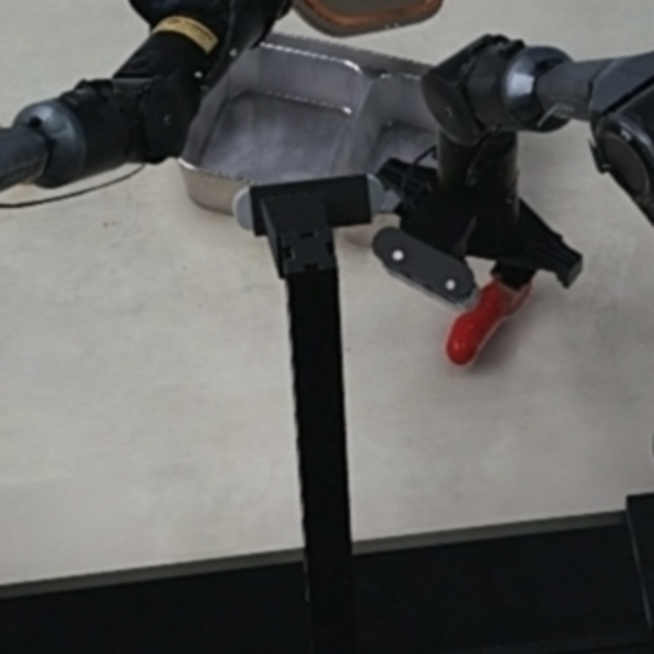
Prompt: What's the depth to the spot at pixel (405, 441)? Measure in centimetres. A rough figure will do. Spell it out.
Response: Two hundred fifty-one centimetres.

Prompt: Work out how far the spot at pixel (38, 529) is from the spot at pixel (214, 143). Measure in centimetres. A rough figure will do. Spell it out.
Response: Thirty-eight centimetres.

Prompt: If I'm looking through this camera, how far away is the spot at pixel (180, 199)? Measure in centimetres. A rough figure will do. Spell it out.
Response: Two hundred sixty-six centimetres.

